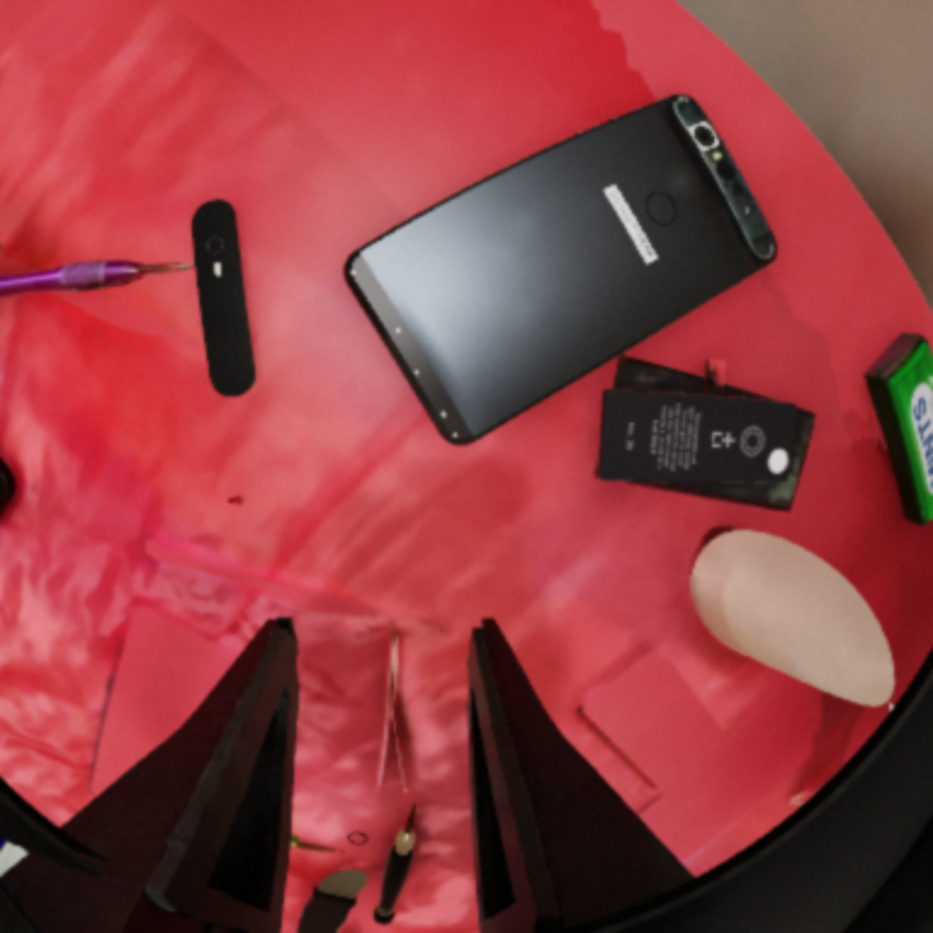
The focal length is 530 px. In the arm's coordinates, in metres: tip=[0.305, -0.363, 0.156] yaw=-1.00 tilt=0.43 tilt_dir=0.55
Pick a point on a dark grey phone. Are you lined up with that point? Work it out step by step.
Dark grey phone: pixel (584, 275)
Where the gripper would land: (394, 519)
Gap right in the picture ~ 0.064 m
Gap up in the picture ~ 0.087 m
Picture right, in the arm's axes = (cos(yaw), sin(yaw)) = (cos(-1.00), sin(-1.00)) = (0.540, -0.841)
Picture up, in the arm's axes = (-sin(yaw), cos(yaw)) = (0.841, 0.540)
Move = gap right * picture right + gap up * picture up = 0.064 * (0.540, -0.841) + 0.087 * (0.841, 0.540) = (0.108, -0.007) m
Goal = tip + move = (0.305, -0.363) + (0.108, -0.007) = (0.413, -0.370) m
Distance to move = sqrt(0.108**2 + (-0.007)**2) = 0.108 m
Lined up (within 0.02 m)? 0.108 >= 0.02, so no
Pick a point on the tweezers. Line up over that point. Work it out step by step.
Tweezers: pixel (385, 722)
Where the gripper would land: (394, 519)
Gap right in the picture ~ -0.006 m
Gap up in the picture ~ -0.089 m
Picture right, in the arm's axes = (cos(yaw), sin(yaw)) = (cos(-1.00), sin(-1.00)) = (0.540, -0.841)
Picture up, in the arm's axes = (-sin(yaw), cos(yaw)) = (0.841, 0.540)
Move = gap right * picture right + gap up * picture up = -0.006 * (0.540, -0.841) + (-0.089) * (0.841, 0.540) = (-0.078, -0.043) m
Goal = tip + move = (0.305, -0.363) + (-0.078, -0.043) = (0.227, -0.406) m
Distance to move = sqrt((-0.078)**2 + (-0.043)**2) = 0.089 m
Lined up to begin with (within 0.02 m)? 0.089 >= 0.02, so no
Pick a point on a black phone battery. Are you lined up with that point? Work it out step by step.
Black phone battery: pixel (645, 443)
Where the gripper would land: (394, 519)
Gap right in the picture ~ 0.089 m
Gap up in the picture ~ 0.030 m
Picture right, in the arm's axes = (cos(yaw), sin(yaw)) = (cos(-1.00), sin(-1.00)) = (0.540, -0.841)
Picture up, in the arm's axes = (-sin(yaw), cos(yaw)) = (0.841, 0.540)
Move = gap right * picture right + gap up * picture up = 0.089 * (0.540, -0.841) + 0.030 * (0.841, 0.540) = (0.073, -0.059) m
Goal = tip + move = (0.305, -0.363) + (0.073, -0.059) = (0.378, -0.422) m
Distance to move = sqrt(0.073**2 + (-0.059)**2) = 0.094 m
Lined up (within 0.02 m)? 0.094 >= 0.02, so no
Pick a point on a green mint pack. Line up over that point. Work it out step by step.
Green mint pack: pixel (909, 409)
Where the gripper would land: (394, 519)
Gap right in the picture ~ 0.230 m
Gap up in the picture ~ 0.049 m
Picture right, in the arm's axes = (cos(yaw), sin(yaw)) = (cos(-1.00), sin(-1.00)) = (0.540, -0.841)
Picture up, in the arm's axes = (-sin(yaw), cos(yaw)) = (0.841, 0.540)
Move = gap right * picture right + gap up * picture up = 0.230 * (0.540, -0.841) + 0.049 * (0.841, 0.540) = (0.165, -0.167) m
Goal = tip + move = (0.305, -0.363) + (0.165, -0.167) = (0.470, -0.530) m
Distance to move = sqrt(0.165**2 + (-0.167)**2) = 0.235 m
Lined up to begin with (within 0.02 m)? 0.235 >= 0.02, so no
